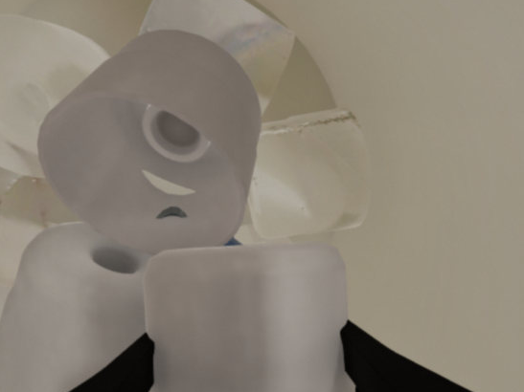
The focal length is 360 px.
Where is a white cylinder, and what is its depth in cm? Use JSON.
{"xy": [193, 108], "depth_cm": 9.0}
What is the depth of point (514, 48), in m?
0.082
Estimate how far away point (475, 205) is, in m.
0.122
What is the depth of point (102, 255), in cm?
13.8
